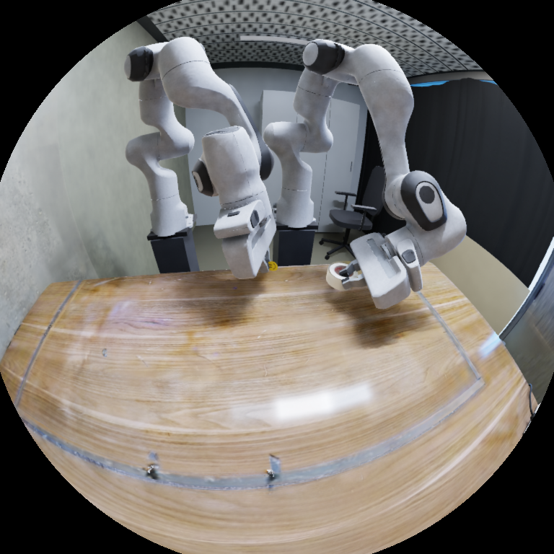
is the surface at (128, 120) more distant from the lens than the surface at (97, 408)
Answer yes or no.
yes

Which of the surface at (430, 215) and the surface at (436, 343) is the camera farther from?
the surface at (436, 343)

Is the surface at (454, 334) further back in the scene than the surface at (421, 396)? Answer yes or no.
yes

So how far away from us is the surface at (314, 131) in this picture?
about 53.0 cm

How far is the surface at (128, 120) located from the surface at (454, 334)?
about 193.9 cm

